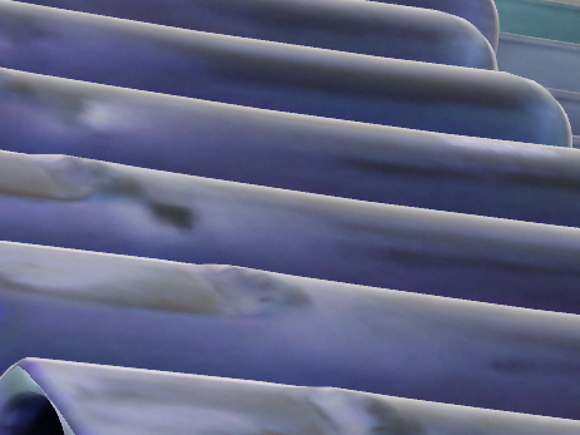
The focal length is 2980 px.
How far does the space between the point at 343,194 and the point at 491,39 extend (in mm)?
156

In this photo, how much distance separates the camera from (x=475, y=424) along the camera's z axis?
1.297ft

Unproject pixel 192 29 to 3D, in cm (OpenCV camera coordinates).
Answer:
(-1.9, -3.6, 56.7)

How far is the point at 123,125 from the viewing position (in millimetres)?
478

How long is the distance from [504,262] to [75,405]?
13.0 cm

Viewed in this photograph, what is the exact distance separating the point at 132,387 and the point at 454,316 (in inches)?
3.01

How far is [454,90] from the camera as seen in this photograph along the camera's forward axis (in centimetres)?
55.9

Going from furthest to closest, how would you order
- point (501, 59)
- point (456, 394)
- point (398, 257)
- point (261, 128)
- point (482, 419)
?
point (501, 59)
point (261, 128)
point (398, 257)
point (456, 394)
point (482, 419)

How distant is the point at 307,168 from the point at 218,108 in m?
0.018

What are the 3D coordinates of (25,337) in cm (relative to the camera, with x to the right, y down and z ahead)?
(-3.4, 1.6, 38.9)

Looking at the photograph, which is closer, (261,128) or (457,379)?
(457,379)

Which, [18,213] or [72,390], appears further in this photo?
[18,213]

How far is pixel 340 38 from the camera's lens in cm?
58.5

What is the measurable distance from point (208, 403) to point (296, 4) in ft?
0.718

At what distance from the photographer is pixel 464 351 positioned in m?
0.429

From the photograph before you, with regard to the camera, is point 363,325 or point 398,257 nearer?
point 363,325

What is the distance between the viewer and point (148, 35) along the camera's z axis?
52.8 cm

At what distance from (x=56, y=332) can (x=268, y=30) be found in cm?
19.3

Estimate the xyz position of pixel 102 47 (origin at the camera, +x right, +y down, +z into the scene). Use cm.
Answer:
(-3.3, -3.0, 51.8)

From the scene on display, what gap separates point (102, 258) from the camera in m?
0.414

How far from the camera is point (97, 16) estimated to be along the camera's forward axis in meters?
0.528

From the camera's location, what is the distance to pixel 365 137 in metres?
0.509

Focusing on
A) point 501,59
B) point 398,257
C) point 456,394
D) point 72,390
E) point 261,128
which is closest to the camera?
point 72,390
